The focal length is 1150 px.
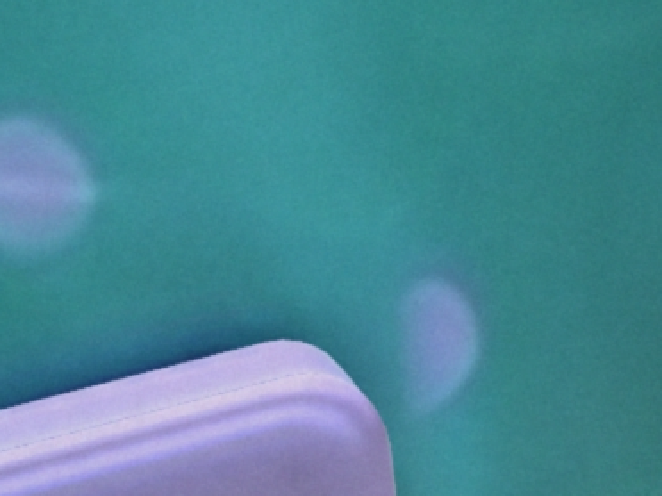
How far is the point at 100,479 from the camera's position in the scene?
7.78 inches

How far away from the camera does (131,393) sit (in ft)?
0.698

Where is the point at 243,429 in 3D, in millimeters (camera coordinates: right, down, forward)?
(-16, 32, 204)

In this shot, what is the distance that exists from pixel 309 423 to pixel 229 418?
0.58 inches

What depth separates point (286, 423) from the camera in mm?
206

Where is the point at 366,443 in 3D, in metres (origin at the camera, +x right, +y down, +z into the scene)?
(0.006, 0.036, 0.213)

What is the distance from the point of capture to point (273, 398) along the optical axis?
0.206 metres

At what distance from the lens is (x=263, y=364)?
21.7 cm

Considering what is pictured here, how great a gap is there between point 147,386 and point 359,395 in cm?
4.0

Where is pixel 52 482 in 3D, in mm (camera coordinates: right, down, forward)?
(-48, 40, 195)

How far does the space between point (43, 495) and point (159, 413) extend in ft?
0.080

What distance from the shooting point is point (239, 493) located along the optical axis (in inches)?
8.18

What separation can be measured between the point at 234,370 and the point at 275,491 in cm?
2.4

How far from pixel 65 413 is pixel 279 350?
0.042 m

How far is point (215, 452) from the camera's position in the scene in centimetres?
20.3

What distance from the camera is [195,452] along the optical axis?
0.202m

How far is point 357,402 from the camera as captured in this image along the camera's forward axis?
212 millimetres
